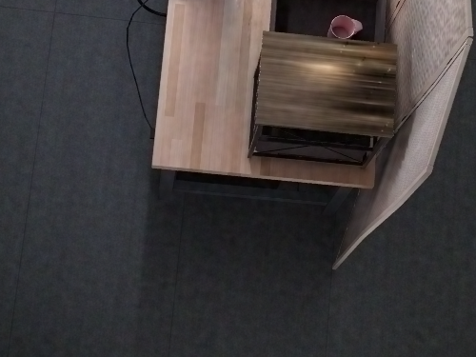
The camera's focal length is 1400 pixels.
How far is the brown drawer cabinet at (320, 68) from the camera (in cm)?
439.0
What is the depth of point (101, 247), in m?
5.417
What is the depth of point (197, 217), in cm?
549.0
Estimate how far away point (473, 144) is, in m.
5.692
